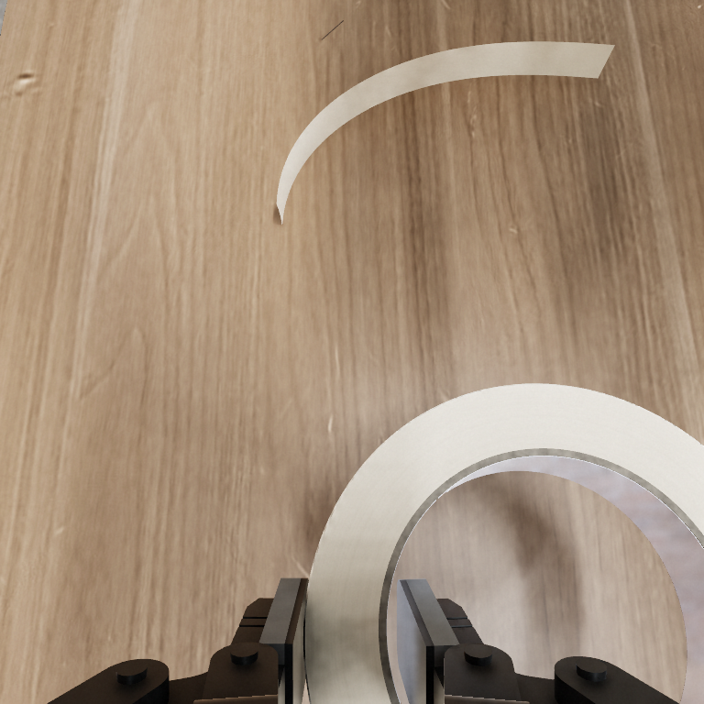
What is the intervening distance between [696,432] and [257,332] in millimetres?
200

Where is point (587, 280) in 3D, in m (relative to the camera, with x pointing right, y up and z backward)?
(0.112, 0.034, -0.290)

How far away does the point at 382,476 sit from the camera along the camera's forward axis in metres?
0.148

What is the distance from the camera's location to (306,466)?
26.2 centimetres

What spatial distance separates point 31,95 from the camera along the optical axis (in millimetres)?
326

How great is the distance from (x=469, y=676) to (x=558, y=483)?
17.1 centimetres

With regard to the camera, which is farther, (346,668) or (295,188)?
(295,188)

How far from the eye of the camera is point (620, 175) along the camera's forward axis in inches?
12.16

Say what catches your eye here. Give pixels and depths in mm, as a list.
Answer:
- cream masking tape (600, 458): 150 mm

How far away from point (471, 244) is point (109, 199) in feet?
0.596

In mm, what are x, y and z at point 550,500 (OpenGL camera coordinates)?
(84, -63, -257)

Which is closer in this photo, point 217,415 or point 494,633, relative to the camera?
point 494,633

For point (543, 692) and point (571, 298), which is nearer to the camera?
point (543, 692)

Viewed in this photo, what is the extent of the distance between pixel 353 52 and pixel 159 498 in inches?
9.96

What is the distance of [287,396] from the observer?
272 millimetres

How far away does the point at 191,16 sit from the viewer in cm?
34.4

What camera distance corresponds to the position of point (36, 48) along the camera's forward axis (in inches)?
13.25

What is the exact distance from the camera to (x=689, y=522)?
5.70 inches
